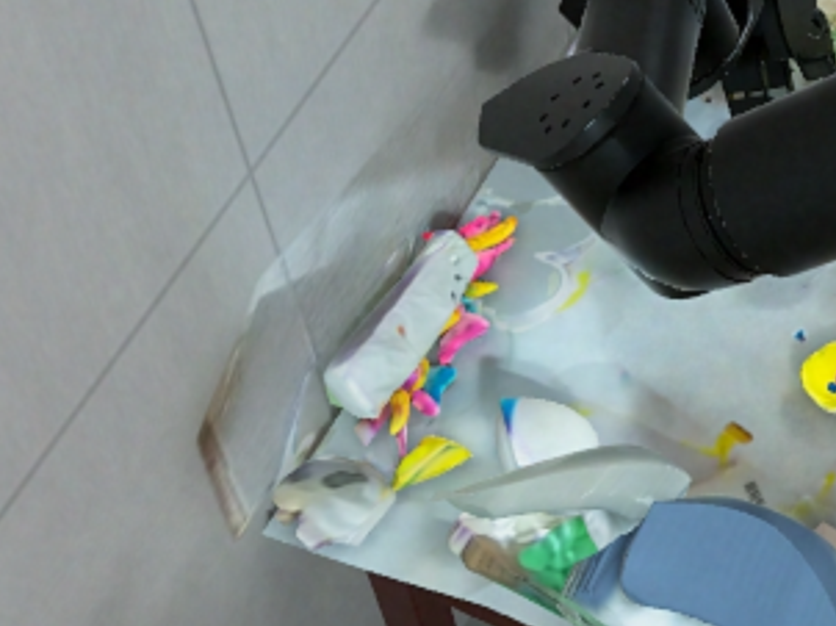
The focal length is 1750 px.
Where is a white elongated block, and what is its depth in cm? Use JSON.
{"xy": [449, 267], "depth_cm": 129.5}
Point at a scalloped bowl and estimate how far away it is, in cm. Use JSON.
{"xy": [818, 378], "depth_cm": 123.4}
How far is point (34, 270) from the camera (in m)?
0.921
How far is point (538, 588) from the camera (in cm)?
112.4
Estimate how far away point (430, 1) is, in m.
1.223
